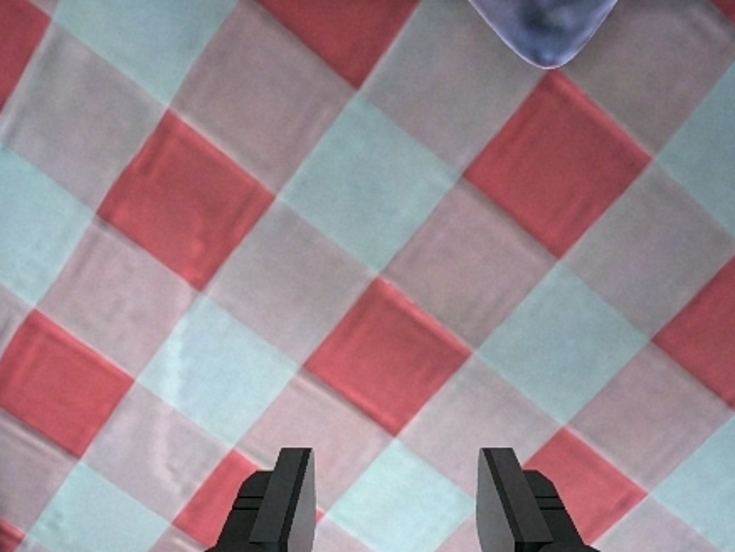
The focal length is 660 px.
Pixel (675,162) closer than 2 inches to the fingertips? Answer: no
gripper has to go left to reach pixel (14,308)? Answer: yes
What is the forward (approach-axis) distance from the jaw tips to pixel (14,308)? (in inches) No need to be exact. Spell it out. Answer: three inches
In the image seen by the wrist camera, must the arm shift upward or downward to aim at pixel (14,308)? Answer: up
